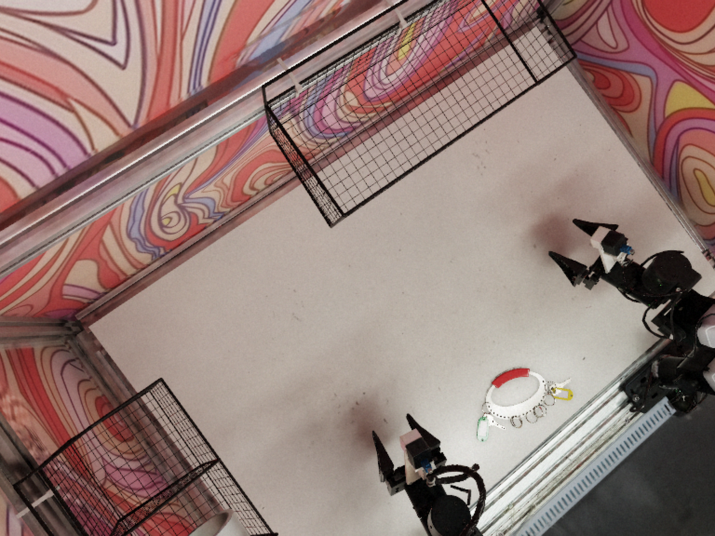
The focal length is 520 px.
Looking at the surface at column 627, row 435 and the black wire basket near column 400, row 23, what sits nearer the lens is the black wire basket near column 400, row 23.
The camera is separated from the surface at column 654, row 454 by 108 cm.
The black wire basket near column 400, row 23 and the surface at column 654, row 454 sit about 100 cm from each other.
By my estimate, the surface at column 294, row 349 is 98 cm from the camera.
In camera coordinates, the surface at column 527, row 350 has a depth of 105 cm.
The range from the camera to the surface at column 642, row 243 is 112 cm.
The depth of the surface at column 141, row 296 is 94 cm.
